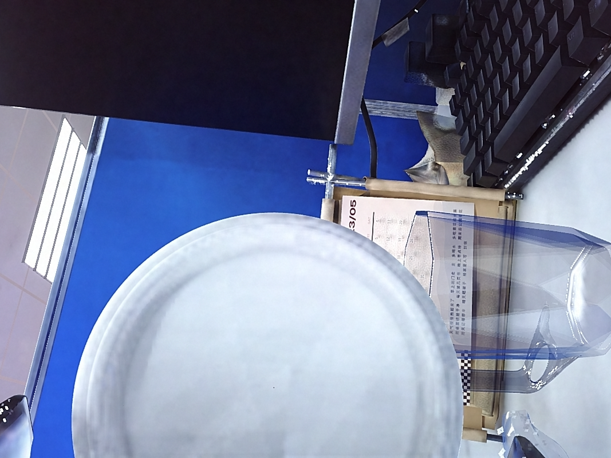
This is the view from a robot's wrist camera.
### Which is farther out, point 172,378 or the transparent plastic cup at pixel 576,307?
transparent plastic cup at pixel 576,307

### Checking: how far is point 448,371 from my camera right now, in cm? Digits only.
10.4

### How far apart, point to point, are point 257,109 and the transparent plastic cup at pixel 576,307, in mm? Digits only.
277

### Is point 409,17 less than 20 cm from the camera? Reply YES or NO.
NO

